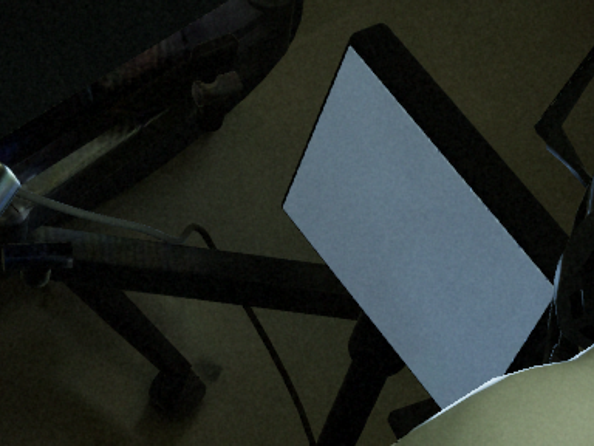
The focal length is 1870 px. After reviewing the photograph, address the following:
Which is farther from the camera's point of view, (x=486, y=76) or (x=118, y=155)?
(x=486, y=76)

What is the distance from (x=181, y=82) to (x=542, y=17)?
4.938ft

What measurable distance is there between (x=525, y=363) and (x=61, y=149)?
30.8cm

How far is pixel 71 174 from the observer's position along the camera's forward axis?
1.064 metres

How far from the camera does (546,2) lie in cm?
255.8

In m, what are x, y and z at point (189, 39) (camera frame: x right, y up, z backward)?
(-0.063, 0.108, -1.100)

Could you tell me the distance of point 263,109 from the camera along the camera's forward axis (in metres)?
2.353

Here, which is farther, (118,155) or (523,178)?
(523,178)

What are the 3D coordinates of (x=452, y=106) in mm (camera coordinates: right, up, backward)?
(74, 56, -891)

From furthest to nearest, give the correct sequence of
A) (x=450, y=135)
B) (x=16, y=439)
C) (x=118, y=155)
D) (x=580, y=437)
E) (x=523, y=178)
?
(x=523, y=178)
(x=16, y=439)
(x=118, y=155)
(x=450, y=135)
(x=580, y=437)

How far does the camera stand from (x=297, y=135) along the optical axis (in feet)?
7.676

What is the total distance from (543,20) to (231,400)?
761mm

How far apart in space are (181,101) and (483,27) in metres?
1.452

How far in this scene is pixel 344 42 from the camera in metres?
2.443

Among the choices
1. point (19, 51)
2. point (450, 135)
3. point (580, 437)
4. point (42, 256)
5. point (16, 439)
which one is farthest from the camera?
point (16, 439)

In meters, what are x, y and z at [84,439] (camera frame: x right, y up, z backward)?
(-0.231, -0.235, -2.041)

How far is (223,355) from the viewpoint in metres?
2.136

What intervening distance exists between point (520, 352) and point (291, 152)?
144.8cm

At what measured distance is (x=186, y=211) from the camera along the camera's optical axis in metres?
2.240

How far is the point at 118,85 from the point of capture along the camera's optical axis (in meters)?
1.070

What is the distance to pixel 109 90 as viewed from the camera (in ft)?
3.499

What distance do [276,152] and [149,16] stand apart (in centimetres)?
53.1

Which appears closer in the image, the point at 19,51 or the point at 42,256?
the point at 42,256
